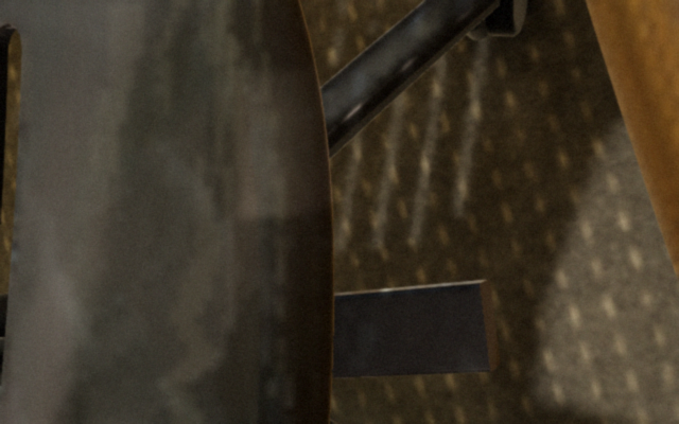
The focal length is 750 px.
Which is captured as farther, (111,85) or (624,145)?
(624,145)

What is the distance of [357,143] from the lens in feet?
1.960

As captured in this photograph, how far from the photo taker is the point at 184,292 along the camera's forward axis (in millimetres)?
107

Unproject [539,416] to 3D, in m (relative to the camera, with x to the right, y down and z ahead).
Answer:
(0.144, 0.147, 0.540)

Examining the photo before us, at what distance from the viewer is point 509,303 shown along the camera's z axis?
54.9 centimetres

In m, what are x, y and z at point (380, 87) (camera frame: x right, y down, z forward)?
(0.025, -0.078, 0.467)

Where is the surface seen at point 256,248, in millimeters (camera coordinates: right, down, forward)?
(-12, 5, 106)

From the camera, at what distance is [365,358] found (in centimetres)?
19.6

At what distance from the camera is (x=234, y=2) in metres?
0.103

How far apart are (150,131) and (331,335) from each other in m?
0.040

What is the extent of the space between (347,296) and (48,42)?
0.110 meters

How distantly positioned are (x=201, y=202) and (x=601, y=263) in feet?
1.532

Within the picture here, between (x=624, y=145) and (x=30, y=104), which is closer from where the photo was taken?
(x=30, y=104)

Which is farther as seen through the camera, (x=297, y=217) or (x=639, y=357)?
(x=639, y=357)

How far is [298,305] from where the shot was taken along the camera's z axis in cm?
10.8

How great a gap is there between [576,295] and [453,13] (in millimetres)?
217

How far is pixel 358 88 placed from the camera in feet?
1.537

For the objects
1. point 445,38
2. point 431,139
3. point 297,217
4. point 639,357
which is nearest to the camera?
point 297,217

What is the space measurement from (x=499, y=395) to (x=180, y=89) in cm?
49.2

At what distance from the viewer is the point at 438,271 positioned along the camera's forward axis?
1.870ft

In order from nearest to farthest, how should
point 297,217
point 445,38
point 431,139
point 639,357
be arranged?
point 297,217 → point 445,38 → point 639,357 → point 431,139

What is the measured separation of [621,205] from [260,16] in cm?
46.5

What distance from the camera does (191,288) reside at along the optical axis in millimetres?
107
